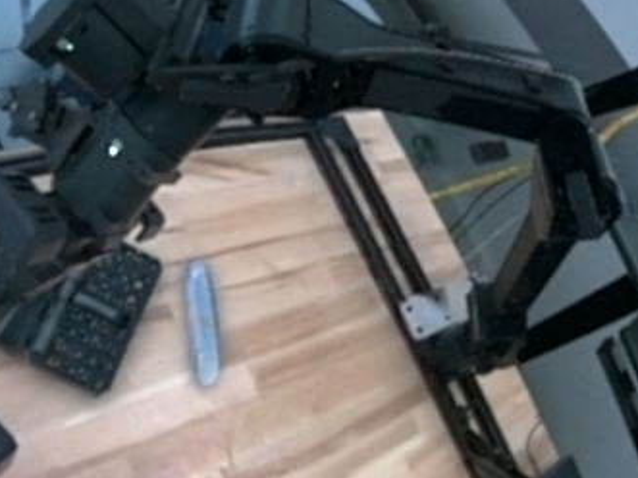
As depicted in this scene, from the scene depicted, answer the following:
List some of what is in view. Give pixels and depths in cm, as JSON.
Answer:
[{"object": "black tool case", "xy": [24, 328], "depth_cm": 49.1}]

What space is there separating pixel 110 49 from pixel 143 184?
0.275ft

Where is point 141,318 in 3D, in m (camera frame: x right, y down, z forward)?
(-0.185, 0.080, 0.572)

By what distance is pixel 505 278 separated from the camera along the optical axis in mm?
543

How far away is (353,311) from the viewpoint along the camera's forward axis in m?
0.713

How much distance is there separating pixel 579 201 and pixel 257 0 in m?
0.239

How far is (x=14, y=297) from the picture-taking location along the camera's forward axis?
0.365 metres

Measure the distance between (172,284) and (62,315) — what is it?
132mm

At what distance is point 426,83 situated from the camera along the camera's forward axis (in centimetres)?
30.9

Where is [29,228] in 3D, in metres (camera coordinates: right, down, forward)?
(-0.148, -0.009, 0.269)

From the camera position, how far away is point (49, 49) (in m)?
0.269

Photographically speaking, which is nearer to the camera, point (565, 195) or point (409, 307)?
point (565, 195)

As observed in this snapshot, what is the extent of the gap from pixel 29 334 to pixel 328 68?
38.2 centimetres

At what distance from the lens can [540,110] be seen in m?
0.323

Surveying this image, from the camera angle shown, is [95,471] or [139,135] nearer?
[139,135]

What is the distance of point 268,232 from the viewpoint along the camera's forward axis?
70.7 cm

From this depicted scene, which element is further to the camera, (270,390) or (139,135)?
(270,390)

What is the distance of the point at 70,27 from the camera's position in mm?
261
